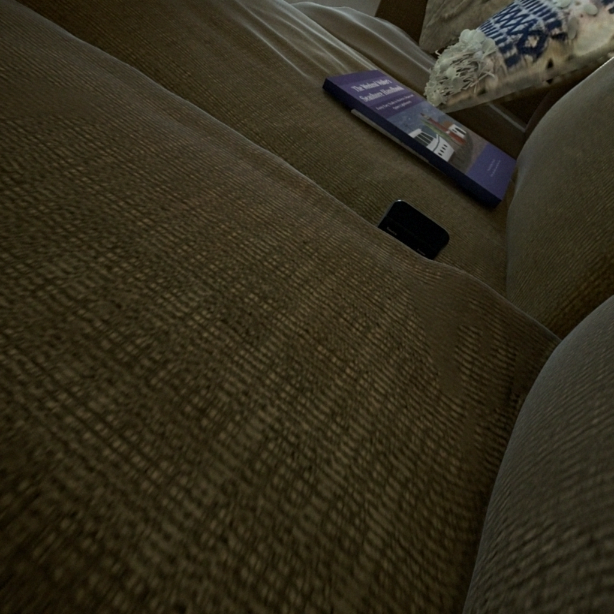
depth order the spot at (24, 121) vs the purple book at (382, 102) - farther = purple book at (382, 102)
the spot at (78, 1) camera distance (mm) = 353
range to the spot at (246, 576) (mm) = 103
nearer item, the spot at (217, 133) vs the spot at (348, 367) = spot at (348, 367)
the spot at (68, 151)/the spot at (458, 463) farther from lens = spot at (68, 151)
